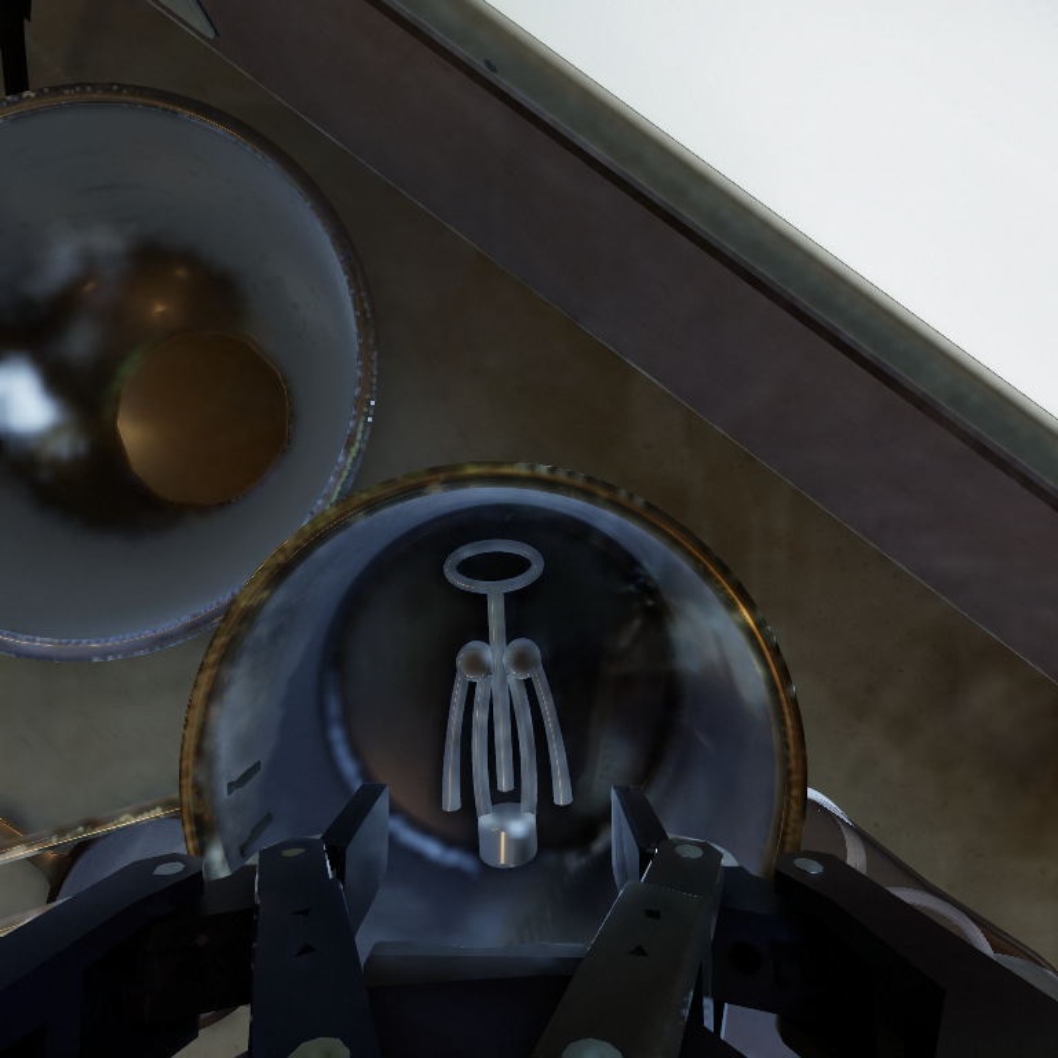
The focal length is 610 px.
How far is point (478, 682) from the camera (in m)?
0.256
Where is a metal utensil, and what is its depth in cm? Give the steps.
Location: (500, 825)
Edge pixels: (507, 540), (507, 867)
Span in pixels = 867 - 540 = 327 px
Actual span ≈ 13.1 cm
Distance = focal length * actual span / span in pixels = 610 * 13.1 / 327 = 24.4 cm
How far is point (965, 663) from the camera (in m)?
0.274
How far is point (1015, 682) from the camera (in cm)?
27.3
